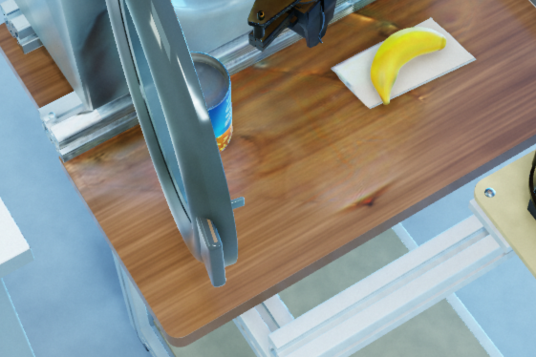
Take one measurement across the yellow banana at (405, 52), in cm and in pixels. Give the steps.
True size: about 7.7 cm
Edge pixels: (373, 85), (430, 28)
Apparent size = sqrt((430 - 373)^2 + (85 - 28)^2) = 81 px
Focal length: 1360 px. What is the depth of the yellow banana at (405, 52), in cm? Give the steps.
Distance from the camera = focal length * true size / apparent size = 1360 * 7.7 / 81 = 129.3 cm
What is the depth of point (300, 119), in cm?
122.8
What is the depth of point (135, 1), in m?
0.876
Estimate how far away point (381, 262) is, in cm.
181.9
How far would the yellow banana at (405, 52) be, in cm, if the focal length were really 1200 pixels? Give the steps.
Distance from the camera = focal length * true size / apparent size = 1200 * 7.7 / 81 = 114.1 cm
